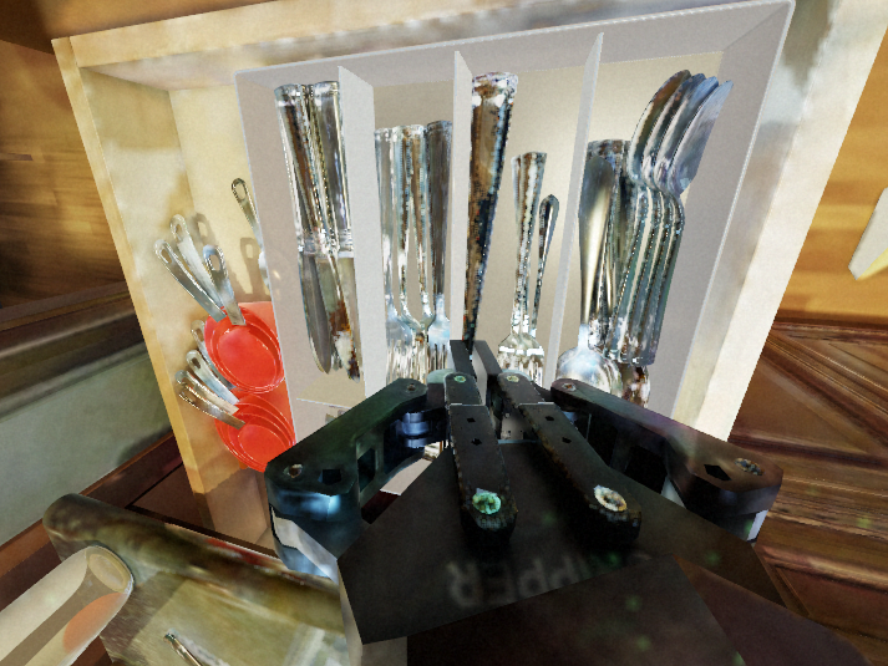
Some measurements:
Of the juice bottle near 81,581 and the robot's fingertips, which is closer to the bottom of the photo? The juice bottle near 81,581
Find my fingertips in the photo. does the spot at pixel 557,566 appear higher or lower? Lower
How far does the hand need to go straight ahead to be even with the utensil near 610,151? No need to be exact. 6 cm
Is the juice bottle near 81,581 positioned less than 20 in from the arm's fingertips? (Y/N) Y
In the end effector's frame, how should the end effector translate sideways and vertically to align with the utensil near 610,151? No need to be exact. Right 9 cm, then up 10 cm
